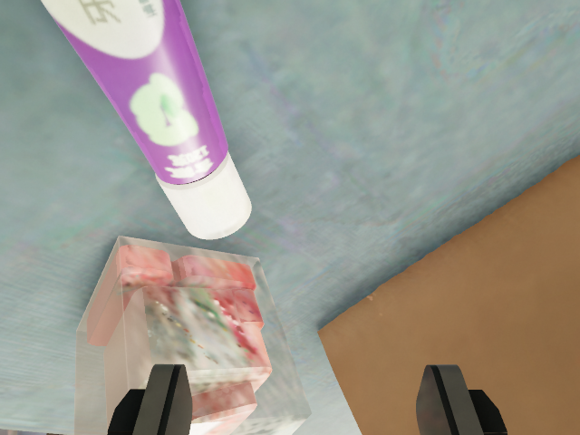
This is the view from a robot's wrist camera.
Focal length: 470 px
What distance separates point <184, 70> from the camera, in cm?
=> 16.5 cm from the camera.
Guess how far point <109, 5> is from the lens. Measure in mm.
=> About 148 mm.
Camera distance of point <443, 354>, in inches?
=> It's about 11.9 in away.
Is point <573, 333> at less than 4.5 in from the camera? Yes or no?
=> No.
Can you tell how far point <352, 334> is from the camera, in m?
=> I'd say 0.341 m.
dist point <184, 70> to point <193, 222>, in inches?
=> I get 2.6 in.
